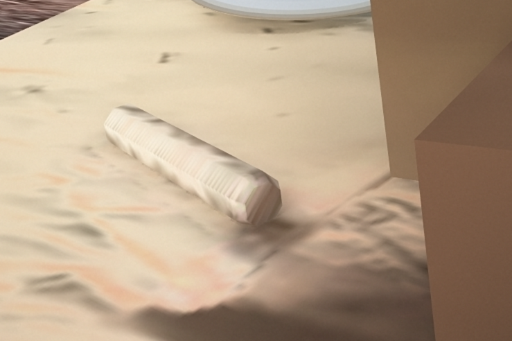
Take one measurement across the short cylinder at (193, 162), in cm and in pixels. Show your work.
Real size ~ 1.2 cm
Endpoints: (180, 186), (206, 142)
Size in the image = sqrt((206 - 180)**2 + (186 - 142)**2) = 51 px
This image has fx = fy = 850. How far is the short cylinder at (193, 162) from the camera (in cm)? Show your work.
Depth = focal length * real size / size in the image = 850 * 1.2 / 51 = 20.0 cm
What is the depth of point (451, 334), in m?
0.094
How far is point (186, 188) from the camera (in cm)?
20.8
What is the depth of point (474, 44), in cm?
16.1
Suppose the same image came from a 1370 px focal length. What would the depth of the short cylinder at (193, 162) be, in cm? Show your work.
Depth = focal length * real size / size in the image = 1370 * 1.2 / 51 = 32.2 cm
